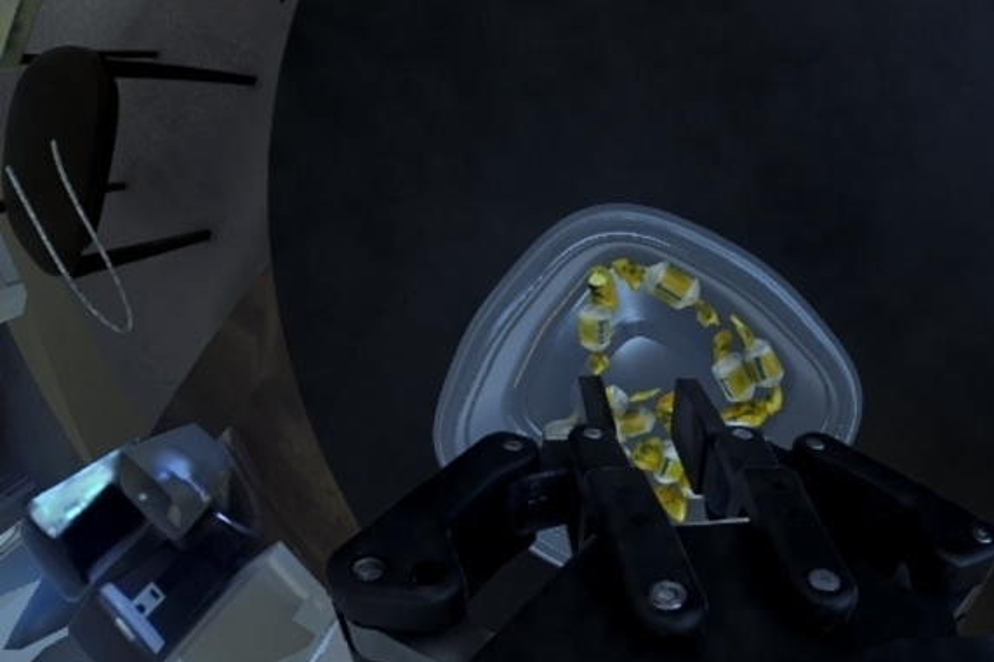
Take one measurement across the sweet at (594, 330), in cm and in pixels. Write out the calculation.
Actual size: about 5.1 cm
Edge pixels: (590, 369), (602, 266)
Size in the image = sqrt((602 - 590)^2 + (369 - 266)^2) = 104 px
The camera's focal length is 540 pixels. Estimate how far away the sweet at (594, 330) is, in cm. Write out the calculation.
Distance = focal length * actual size / size in the image = 540 * 5.1 / 104 = 26.5 cm
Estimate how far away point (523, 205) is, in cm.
25.6
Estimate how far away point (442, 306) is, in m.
0.282
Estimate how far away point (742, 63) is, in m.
0.213
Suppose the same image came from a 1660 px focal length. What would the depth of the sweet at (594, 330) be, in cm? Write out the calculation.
Distance = focal length * actual size / size in the image = 1660 * 5.1 / 104 = 81.4 cm
